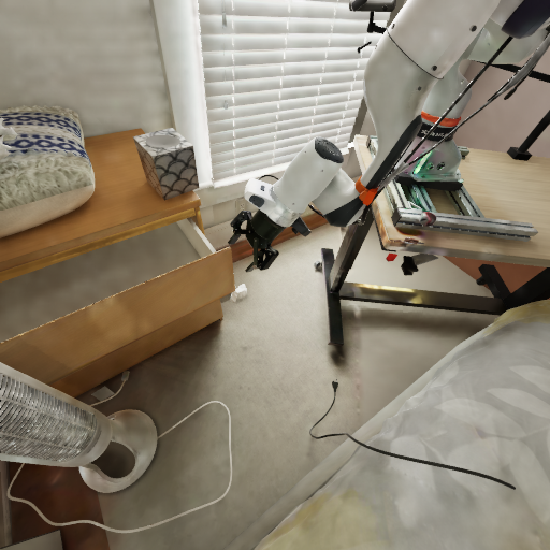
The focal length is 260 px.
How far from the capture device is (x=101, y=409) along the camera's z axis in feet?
3.46

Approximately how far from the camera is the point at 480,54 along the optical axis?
0.60 meters

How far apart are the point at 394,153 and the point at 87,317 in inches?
27.40

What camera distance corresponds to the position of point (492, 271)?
1.56 metres

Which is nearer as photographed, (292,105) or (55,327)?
(55,327)

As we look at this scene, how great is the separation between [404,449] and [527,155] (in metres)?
1.26

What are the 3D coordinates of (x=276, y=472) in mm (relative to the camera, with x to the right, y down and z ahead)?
(6, 738, 979)

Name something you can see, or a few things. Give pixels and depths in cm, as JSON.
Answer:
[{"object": "white tower fan", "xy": [32, 411], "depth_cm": 48.3}]

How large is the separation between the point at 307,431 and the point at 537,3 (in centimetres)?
124.9

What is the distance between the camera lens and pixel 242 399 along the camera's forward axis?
1.13 metres

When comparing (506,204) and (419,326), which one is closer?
(506,204)

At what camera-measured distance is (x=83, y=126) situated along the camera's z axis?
0.87 metres

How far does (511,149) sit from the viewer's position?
1094 millimetres

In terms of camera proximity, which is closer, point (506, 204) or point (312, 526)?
point (312, 526)

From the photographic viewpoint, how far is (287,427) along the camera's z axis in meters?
1.08

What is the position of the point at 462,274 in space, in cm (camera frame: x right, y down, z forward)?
(124.0, -0.4, 172.9)

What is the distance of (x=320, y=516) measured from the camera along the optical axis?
476 mm

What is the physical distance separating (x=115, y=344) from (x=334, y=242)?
1464 mm
